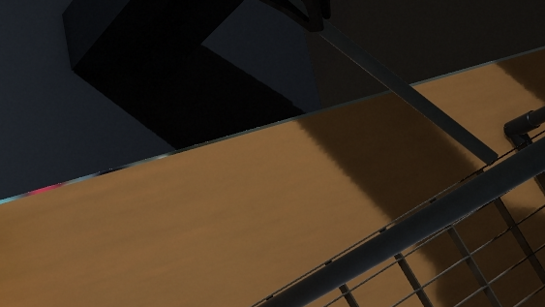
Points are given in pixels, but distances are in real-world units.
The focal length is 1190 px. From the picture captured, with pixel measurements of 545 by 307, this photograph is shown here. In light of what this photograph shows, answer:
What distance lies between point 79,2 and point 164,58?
13.2 cm

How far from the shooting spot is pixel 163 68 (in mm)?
1580

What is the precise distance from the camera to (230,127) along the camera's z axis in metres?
1.61

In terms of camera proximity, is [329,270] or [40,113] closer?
[329,270]

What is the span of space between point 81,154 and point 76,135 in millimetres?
26

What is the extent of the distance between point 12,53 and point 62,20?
89 mm

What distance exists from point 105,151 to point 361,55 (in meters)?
0.55

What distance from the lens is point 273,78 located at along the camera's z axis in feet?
5.51

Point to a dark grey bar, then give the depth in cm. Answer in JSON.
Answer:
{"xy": [343, 44], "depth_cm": 104.4}

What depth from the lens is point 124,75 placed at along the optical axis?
61.48 inches

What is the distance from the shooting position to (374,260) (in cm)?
64.8

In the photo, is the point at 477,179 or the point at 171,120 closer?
the point at 477,179

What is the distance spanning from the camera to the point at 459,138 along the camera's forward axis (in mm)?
1072

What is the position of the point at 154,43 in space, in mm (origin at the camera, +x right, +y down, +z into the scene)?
(-152, -142, 1531)

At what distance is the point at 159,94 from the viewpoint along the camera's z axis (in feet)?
5.17

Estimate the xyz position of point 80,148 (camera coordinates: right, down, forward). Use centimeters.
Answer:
(-24.0, -0.6, 149.1)

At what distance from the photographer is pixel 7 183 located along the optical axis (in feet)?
4.68

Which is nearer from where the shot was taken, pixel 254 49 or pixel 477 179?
pixel 477 179
